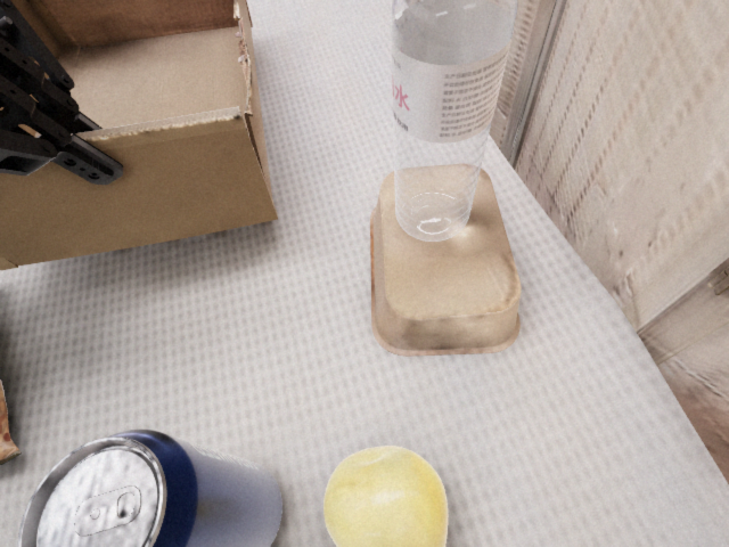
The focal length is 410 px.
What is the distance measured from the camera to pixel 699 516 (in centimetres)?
26.2

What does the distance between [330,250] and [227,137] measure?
14.1cm

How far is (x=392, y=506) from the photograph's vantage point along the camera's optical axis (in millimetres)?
219

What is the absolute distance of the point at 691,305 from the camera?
265 mm

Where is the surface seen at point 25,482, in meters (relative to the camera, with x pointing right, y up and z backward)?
(-0.256, -0.158, -0.310)

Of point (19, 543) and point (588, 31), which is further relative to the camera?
point (588, 31)

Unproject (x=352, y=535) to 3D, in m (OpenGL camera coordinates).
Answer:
(-0.006, -0.141, -0.221)

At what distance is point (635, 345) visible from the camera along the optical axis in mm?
312

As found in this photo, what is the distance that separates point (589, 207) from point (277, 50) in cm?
45.0

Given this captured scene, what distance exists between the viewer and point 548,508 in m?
0.27

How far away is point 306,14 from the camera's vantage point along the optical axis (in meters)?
0.61

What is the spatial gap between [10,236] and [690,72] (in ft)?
1.69

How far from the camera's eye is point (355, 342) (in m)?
0.34

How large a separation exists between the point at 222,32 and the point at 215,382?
1.529 ft

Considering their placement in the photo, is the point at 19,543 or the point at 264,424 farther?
the point at 264,424

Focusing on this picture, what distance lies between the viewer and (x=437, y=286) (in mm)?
306

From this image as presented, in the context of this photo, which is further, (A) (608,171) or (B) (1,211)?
(A) (608,171)

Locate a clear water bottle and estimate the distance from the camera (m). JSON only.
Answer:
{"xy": [457, 81], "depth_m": 0.196}
